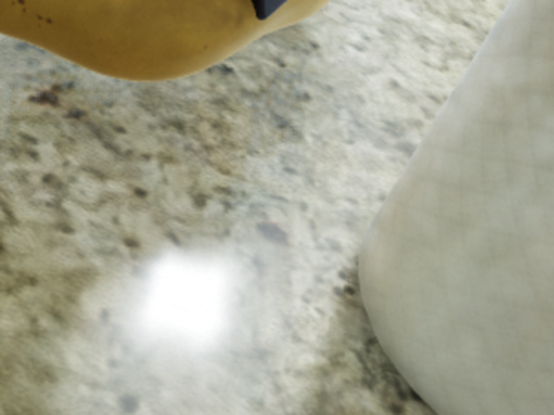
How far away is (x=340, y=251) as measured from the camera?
0.449 metres

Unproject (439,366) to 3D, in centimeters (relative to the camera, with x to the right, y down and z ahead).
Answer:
(5.1, 5.0, 40.3)

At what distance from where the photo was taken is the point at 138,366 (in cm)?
37.6

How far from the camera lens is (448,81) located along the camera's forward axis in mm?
556

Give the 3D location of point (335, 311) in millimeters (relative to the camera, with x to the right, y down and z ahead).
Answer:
(19, 34, 426)

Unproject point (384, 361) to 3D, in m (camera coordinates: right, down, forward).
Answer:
(0.035, 0.050, 0.420)

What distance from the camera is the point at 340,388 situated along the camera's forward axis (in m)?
0.403

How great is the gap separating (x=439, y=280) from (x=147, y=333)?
0.090 metres

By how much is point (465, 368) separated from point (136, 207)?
0.385ft

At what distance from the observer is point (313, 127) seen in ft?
1.615

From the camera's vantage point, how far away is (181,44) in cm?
38.3

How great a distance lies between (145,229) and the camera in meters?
0.417

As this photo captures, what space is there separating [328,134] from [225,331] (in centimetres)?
11.9

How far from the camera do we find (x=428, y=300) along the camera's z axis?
40.1 cm

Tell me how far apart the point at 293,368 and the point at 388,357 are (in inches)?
1.42

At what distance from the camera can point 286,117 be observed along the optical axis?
0.489m
